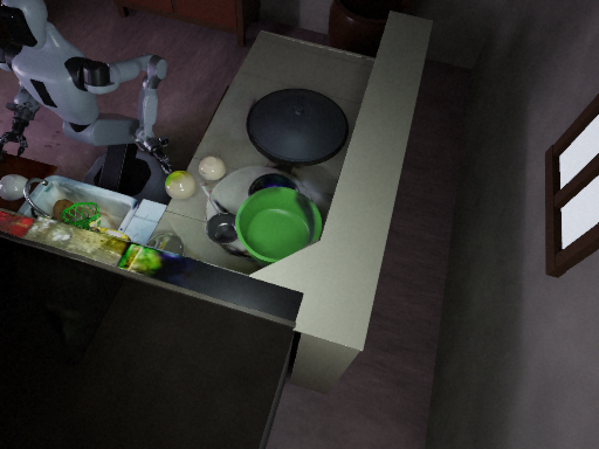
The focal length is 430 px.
Input: how wide the dark grey pot lid at <282, 130> is (m)? Leave out the unit.
Output: 0.53
Input: The cream bowl at <218, 170> less wide than 0.21 m? Answer yes or no.
Output: Yes
